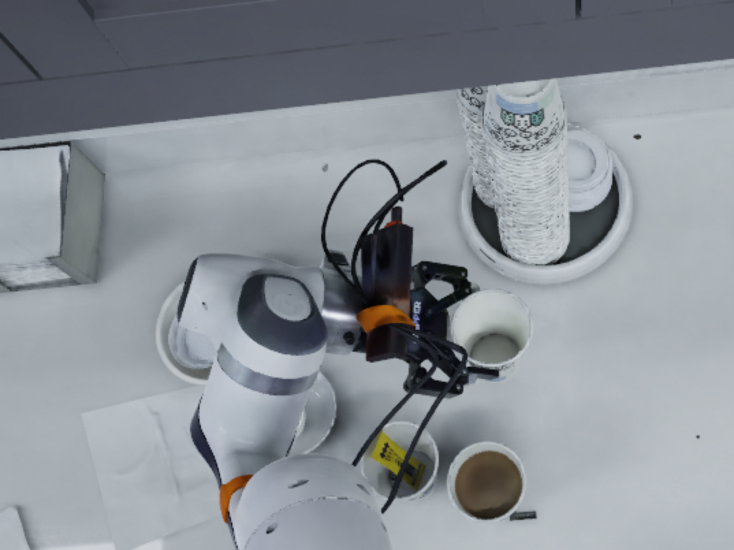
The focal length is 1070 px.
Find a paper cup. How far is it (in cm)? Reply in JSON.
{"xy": [483, 490], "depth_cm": 121.4}
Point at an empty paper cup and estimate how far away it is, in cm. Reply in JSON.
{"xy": [505, 341], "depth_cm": 126.9}
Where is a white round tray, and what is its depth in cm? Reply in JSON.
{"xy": [587, 241], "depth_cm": 139.9}
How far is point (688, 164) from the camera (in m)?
1.44
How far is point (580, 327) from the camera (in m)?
1.37
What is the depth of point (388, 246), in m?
1.07
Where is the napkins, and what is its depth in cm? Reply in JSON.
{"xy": [18, 197], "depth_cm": 139.8}
